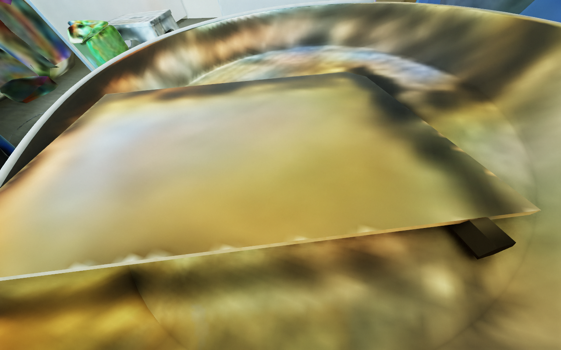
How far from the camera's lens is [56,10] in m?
0.974

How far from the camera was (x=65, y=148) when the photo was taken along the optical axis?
0.080 m

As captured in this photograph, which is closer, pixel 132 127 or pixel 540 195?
pixel 540 195

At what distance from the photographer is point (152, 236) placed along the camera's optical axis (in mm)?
50

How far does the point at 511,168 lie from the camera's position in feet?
0.209

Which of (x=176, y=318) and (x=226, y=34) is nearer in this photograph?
(x=176, y=318)

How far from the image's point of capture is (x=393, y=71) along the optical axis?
10.8cm

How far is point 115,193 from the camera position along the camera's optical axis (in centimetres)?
6.2

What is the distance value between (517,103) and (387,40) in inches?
3.18

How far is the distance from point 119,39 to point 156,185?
49.16 inches

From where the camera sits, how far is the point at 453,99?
0.288ft

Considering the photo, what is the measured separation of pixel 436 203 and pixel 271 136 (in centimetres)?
5.7

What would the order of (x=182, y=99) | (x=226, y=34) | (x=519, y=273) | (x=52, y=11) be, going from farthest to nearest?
(x=52, y=11), (x=226, y=34), (x=182, y=99), (x=519, y=273)

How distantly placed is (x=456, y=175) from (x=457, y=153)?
1.1cm

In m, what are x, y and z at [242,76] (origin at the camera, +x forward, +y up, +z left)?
(0.142, 0.074, 0.029)

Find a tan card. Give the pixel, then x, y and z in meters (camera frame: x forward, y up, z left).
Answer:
(250, 140), at (0.075, 0.014, 0.012)

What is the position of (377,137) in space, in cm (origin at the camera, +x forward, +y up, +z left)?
(7.1, 1.4, -3.7)

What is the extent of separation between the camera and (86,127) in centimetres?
9.1
